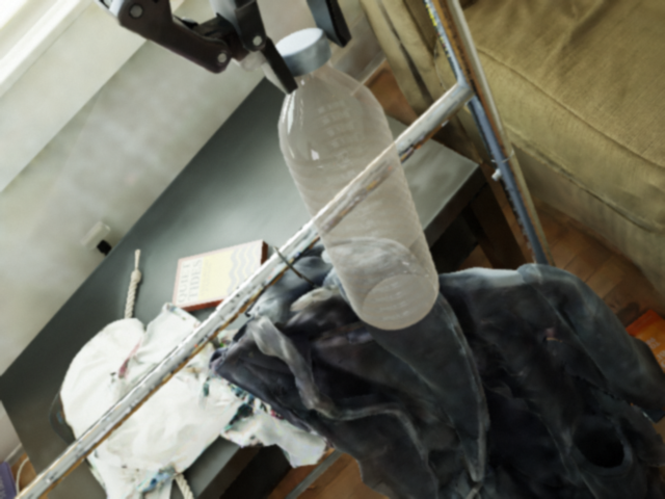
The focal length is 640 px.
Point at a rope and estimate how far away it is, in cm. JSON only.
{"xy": [132, 288], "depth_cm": 122.9}
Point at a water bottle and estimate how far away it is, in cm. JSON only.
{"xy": [399, 269], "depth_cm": 39.9}
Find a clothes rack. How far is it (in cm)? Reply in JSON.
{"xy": [474, 92], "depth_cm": 56.9}
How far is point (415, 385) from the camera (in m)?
0.911
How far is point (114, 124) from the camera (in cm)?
142.2
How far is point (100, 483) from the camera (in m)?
1.076
